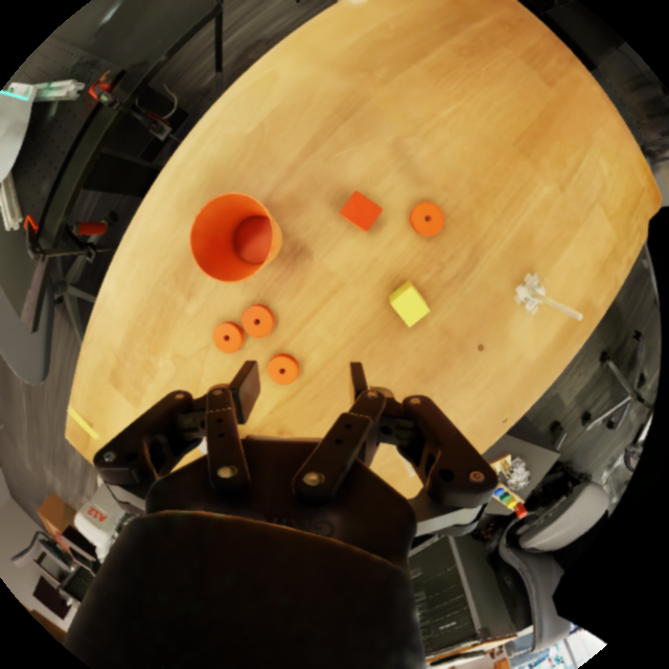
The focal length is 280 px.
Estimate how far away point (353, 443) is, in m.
0.09
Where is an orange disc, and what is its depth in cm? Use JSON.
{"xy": [228, 347], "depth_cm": 31.9}
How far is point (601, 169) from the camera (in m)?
0.24
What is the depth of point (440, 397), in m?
0.35
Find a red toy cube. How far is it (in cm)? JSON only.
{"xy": [355, 212], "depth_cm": 25.3}
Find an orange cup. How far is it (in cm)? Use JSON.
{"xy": [231, 239], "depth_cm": 28.5}
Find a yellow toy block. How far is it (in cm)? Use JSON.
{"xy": [406, 303], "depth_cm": 28.3}
